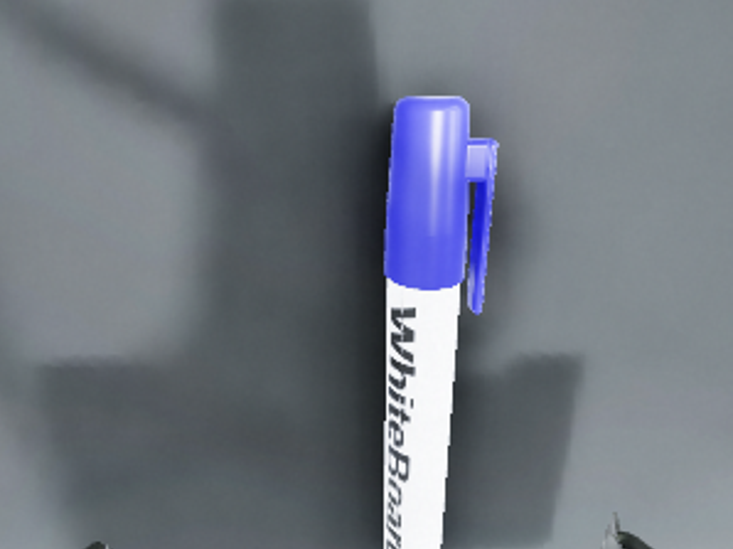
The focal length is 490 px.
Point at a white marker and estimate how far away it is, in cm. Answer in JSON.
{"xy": [431, 358], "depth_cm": 10.8}
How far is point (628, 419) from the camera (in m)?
0.136
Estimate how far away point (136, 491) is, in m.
0.144
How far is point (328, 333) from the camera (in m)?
0.125
